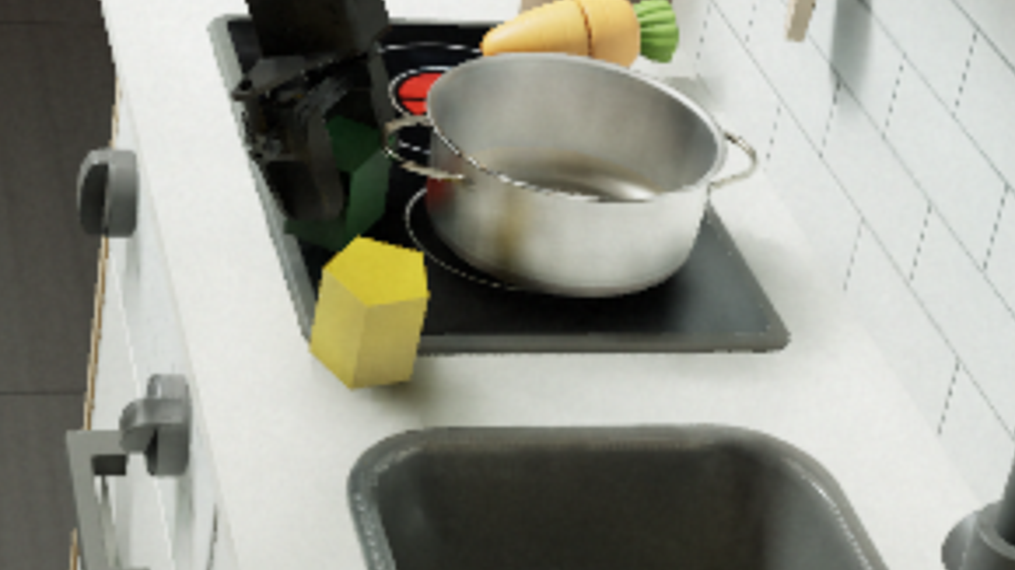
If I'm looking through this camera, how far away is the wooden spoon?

100.6 cm

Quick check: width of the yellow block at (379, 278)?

3.7 cm

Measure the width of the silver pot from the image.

12.4 cm

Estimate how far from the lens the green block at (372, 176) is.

99.0 cm

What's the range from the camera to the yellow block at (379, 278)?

90.1 cm

